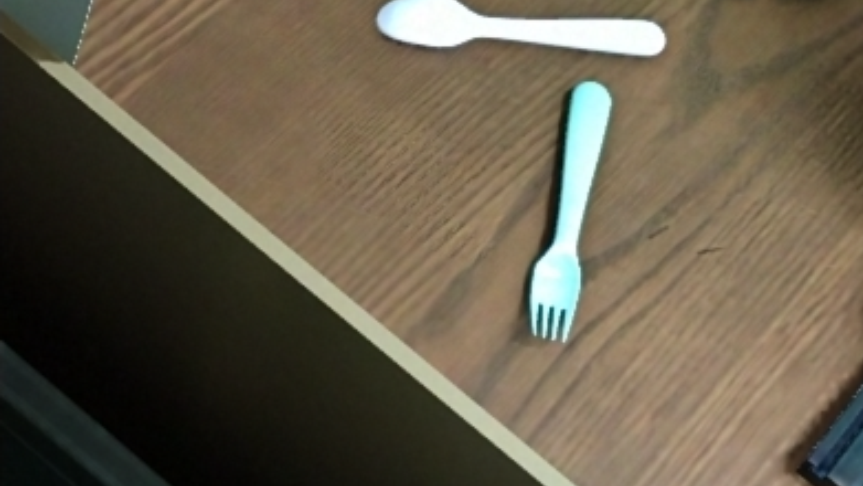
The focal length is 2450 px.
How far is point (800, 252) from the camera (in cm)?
133.4
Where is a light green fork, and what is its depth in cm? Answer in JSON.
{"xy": [559, 270], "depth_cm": 128.3}
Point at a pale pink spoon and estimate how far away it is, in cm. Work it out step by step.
Position in the image: (462, 25)
Opposite edges: (377, 16), (659, 29)
Apparent size = sqrt((659 - 377)**2 + (29 - 16)**2) = 282 px
Actual size ~ 15.8 cm
Depth = focal length * actual size / apparent size = 2450 * 15.8 / 282 = 137.3 cm
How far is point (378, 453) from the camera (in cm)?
62.8
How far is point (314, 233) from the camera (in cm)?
126.0
